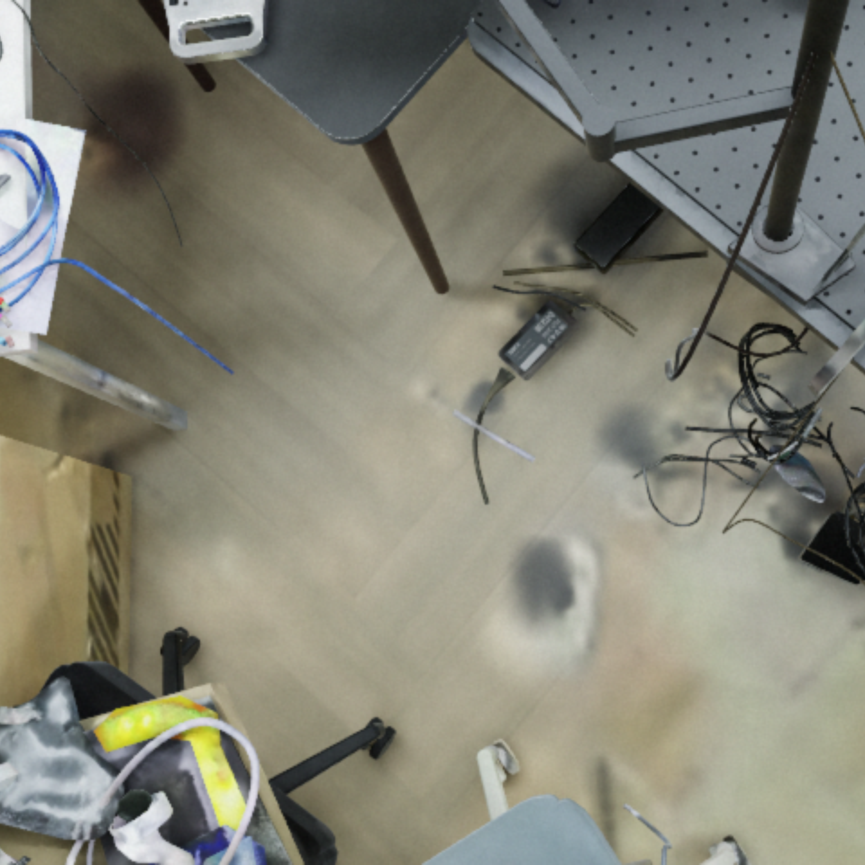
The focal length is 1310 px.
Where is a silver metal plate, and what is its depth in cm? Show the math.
Position in the image: (249, 9)
Endpoints: (169, 32), (266, 32)
Apparent size = 266 - 169 = 97 px
True size ≈ 13.1 cm
Distance = focal length · true size / apparent size = 1310 · 13.1 / 97 = 176.9 cm
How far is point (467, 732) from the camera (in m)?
2.272
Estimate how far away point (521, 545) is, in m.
2.307
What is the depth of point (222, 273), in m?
2.486
